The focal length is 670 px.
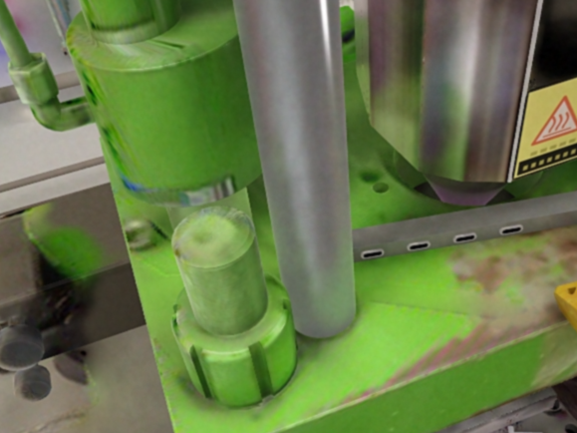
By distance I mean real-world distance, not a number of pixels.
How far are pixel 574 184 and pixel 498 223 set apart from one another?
0.069 meters

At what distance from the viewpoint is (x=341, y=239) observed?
30.3 cm

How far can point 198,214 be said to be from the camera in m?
0.285

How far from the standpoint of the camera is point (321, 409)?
31.7 cm

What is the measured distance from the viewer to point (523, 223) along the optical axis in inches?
14.74

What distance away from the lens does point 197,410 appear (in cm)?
32.3

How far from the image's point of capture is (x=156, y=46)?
0.290 metres

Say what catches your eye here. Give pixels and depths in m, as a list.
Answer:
- grey bar (534,216): 0.373 m

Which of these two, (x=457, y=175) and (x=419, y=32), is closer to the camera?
(x=419, y=32)

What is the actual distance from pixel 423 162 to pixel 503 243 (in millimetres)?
69

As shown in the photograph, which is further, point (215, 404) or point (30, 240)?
point (30, 240)

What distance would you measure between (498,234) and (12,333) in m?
0.417

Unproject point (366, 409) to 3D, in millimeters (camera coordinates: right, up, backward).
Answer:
(38, -93, -326)

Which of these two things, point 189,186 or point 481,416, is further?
point 481,416

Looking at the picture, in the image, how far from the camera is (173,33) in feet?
0.970

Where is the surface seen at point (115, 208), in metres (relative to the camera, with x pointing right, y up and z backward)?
(-0.174, 0.008, -0.669)

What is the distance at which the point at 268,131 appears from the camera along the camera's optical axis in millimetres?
258

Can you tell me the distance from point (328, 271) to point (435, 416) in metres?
0.110
